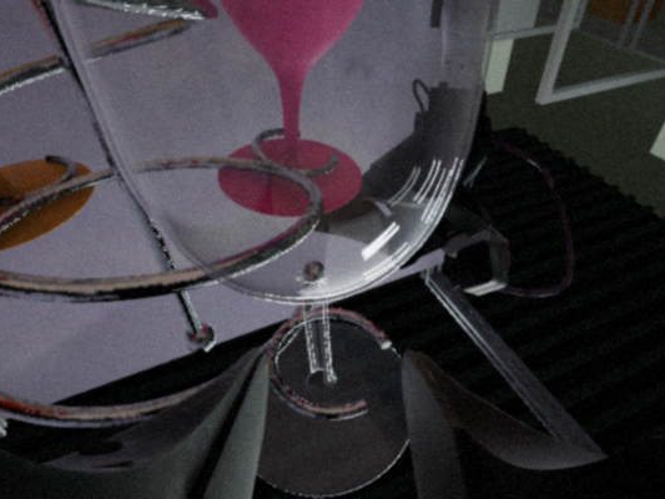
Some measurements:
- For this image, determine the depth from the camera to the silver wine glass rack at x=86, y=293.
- 4.4 inches
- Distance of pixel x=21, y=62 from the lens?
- 22.2 inches
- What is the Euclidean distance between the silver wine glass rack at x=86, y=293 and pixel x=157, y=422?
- 1.7 inches
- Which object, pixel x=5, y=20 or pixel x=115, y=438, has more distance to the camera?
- Pixel x=5, y=20
